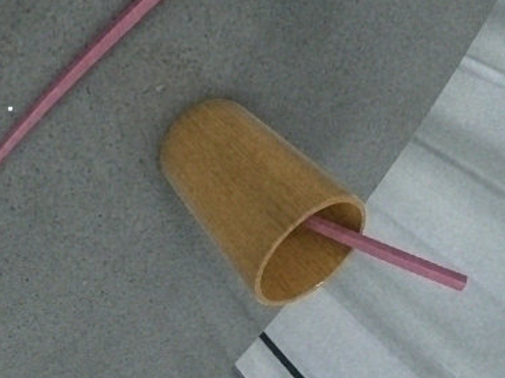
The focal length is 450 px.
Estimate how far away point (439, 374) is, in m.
0.440
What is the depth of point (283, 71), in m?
0.346
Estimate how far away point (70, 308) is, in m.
0.340
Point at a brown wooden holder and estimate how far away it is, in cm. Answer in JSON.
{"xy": [229, 156], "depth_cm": 26.5}
